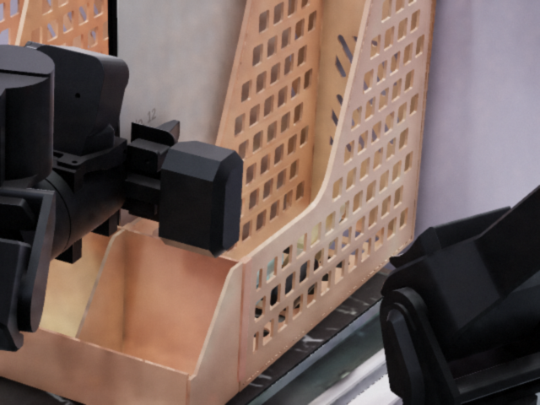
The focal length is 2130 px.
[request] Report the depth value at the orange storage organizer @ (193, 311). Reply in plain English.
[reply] Approximately 1.29 meters.
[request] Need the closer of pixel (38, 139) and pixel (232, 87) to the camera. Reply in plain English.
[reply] Pixel (38, 139) is the nearer one.
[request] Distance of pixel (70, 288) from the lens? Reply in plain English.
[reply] It's roughly 1.33 meters from the lens.
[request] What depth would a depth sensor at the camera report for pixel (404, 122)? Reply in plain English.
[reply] Depth: 1.44 meters.
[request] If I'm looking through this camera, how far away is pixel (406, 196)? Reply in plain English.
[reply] Roughly 1.48 meters from the viewpoint.
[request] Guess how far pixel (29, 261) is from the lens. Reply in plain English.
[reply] 1.10 meters or so.
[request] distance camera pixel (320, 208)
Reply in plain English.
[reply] It's about 1.35 meters away.
